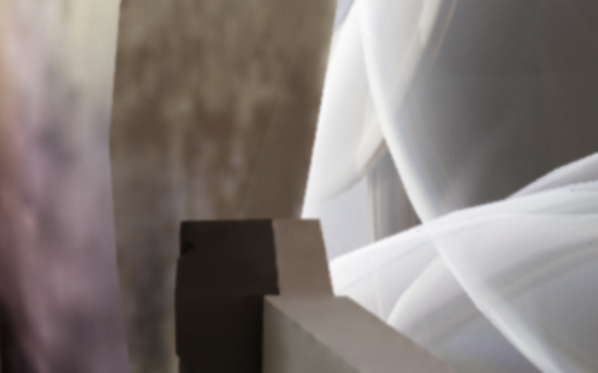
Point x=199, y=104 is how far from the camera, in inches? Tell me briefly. Measured from the camera, point x=199, y=104 is 5.1 inches away.
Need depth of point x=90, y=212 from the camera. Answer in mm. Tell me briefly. From the viewpoint of this photo, point x=90, y=212 is 85 millimetres away.
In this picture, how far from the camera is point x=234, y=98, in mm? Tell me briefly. Point x=234, y=98 has a depth from the camera of 157 millimetres.
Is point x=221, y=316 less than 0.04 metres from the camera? No
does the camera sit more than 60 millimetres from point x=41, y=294 Yes
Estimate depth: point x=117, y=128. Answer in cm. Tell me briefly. The distance between the lens and point x=117, y=128 is 8.7 centimetres.
